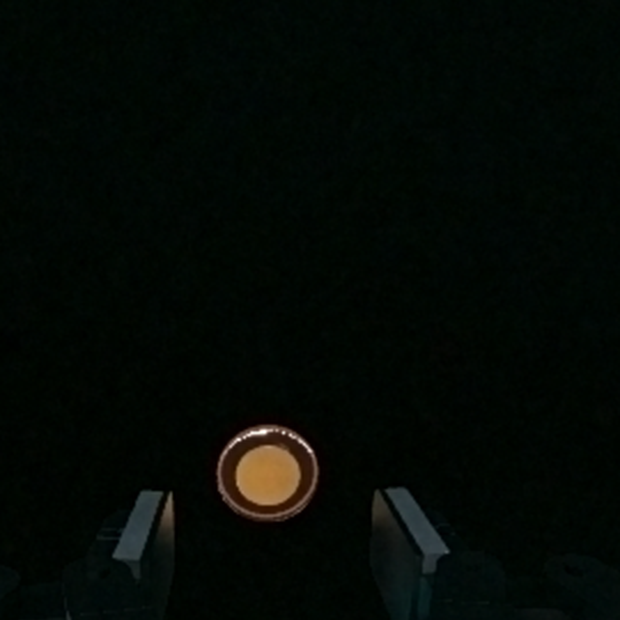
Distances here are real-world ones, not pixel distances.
Distance of point x=258, y=398 relative to point x=272, y=377?
0.3 inches

How far apart are point x=217, y=517 and point x=258, y=157 in real space, point to point?
A. 4.2 inches
B. 2.6 inches
A.

what is distance between point x=600, y=40 and point x=251, y=618
A. 8.4 inches
B. 16.2 inches
C. 2.3 inches
D. 4.4 inches
A.

